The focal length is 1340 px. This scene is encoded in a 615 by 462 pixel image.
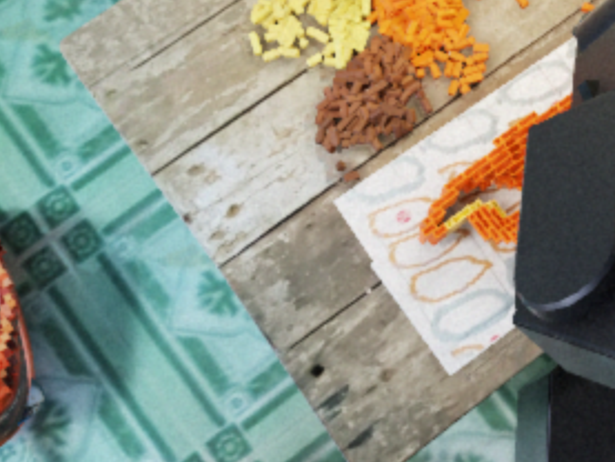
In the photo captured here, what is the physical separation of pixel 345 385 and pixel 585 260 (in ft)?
1.43

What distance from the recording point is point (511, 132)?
1.20 m

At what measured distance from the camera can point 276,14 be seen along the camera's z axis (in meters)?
1.25

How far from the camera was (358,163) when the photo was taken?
48.70 inches

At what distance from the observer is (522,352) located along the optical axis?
47.31 inches

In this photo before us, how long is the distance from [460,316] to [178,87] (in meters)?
0.34

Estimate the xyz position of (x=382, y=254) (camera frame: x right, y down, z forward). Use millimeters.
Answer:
(69, 21, 1218)

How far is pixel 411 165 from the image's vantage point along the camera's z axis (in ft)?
4.05

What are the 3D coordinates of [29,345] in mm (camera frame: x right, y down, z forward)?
(-307, 126, 1519)

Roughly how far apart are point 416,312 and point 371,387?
7.8 cm

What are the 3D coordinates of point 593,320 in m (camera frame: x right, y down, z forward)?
(0.171, 0.054, 0.795)

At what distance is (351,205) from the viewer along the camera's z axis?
4.027 feet

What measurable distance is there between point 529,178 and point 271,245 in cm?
38.8

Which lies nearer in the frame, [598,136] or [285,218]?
[598,136]

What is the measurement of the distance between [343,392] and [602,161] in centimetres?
43.1

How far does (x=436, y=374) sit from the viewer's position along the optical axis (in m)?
1.20

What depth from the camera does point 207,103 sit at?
4.098ft

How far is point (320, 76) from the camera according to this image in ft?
4.11

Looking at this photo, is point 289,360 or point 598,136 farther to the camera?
point 289,360

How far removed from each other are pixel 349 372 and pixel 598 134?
41.8cm

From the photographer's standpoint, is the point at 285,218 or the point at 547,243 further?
the point at 285,218
